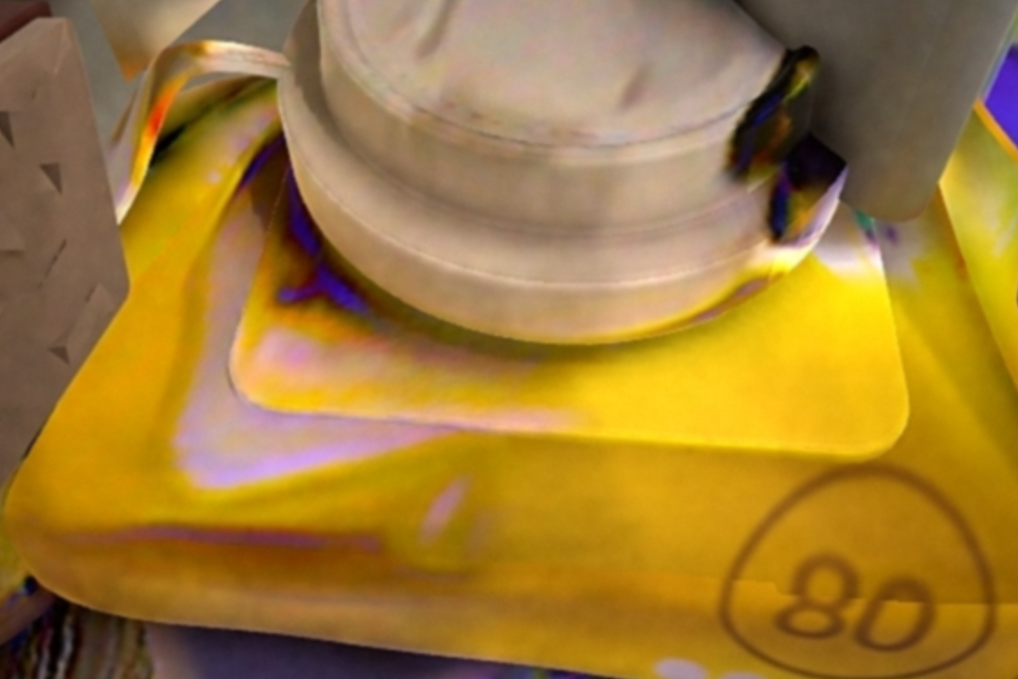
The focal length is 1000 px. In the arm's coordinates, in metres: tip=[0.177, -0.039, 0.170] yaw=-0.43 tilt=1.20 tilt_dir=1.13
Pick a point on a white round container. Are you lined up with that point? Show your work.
White round container: at (615, 156)
Spot straight below the gripper: (545, 578)
Error right in the picture ≈ 0.008 m
Error up in the picture ≈ 0.036 m
Picture right, in the arm's axes = (cos(yaw), sin(yaw)) = (cos(-0.43), sin(-0.43)) = (0.909, -0.417)
Picture up, in the arm's axes = (-sin(yaw), cos(yaw)) = (0.417, 0.909)
Move = error right · picture right + error up · picture up = 0.008 · (0.909, -0.417) + 0.036 · (0.417, 0.909) = (0.022, 0.029) m
Target = tip + move = (0.177, -0.039) + (0.022, 0.029) = (0.199, -0.010) m
Length of the move = √(0.022² + 0.029²) = 0.036 m
Lined up (within 0.02 m)? 0.036 ≥ 0.02, so no
